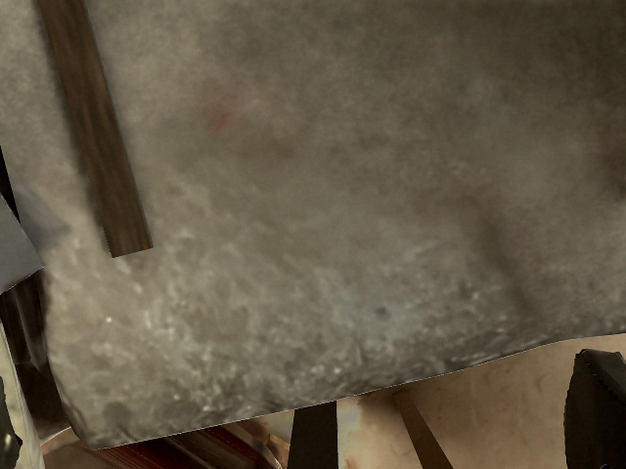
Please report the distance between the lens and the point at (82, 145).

36.1cm

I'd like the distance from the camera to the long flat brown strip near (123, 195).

36.3cm

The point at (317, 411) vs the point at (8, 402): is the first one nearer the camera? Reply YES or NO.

NO

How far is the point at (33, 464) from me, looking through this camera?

39.4cm

